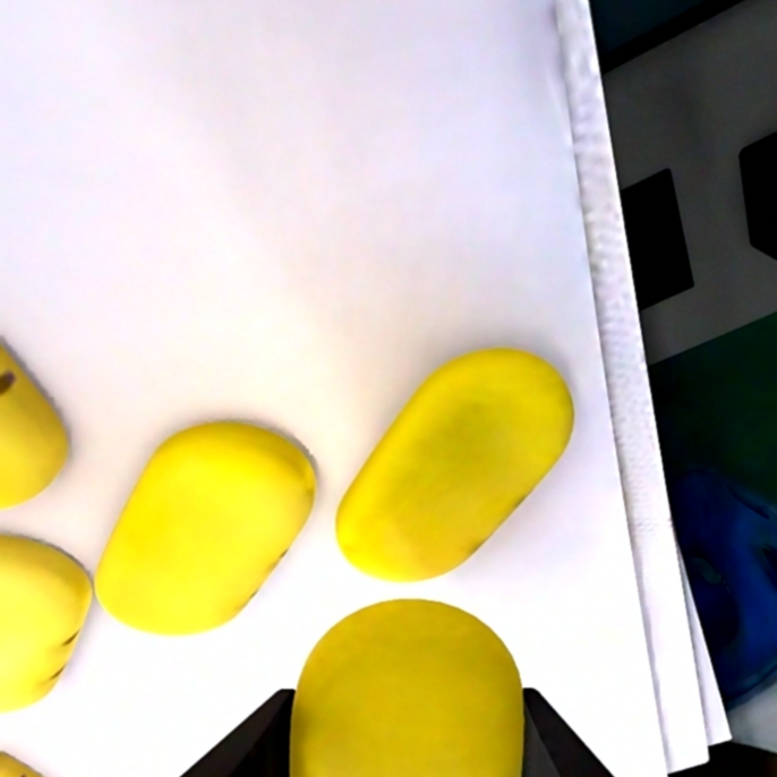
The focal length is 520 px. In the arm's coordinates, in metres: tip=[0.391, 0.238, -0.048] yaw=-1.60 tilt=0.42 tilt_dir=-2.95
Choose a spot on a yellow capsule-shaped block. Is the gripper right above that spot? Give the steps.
Yellow capsule-shaped block: at (492, 404)
Spot straight below the gripper: (398, 524)
Gap right in the picture: about 0.023 m
Gap up in the picture: about 0.036 m
Picture right, in the arm's axes = (cos(yaw), sin(yaw)) = (cos(-1.60), sin(-1.60)) = (-0.029, -1.000)
Picture up, in the arm's axes = (-sin(yaw), cos(yaw)) = (1.000, -0.029)
Move = gap right * picture right + gap up * picture up = 0.023 * (-0.029, -1.000) + 0.036 * (1.000, -0.029) = (0.035, -0.024) m
Goal = tip + move = (0.391, 0.238) + (0.035, -0.024) = (0.426, 0.214) m
Distance to move = sqrt(0.035^2 + (-0.024)^2) = 0.042 m
Lined up (within 0.02 m)? 0.042 >= 0.02, so no
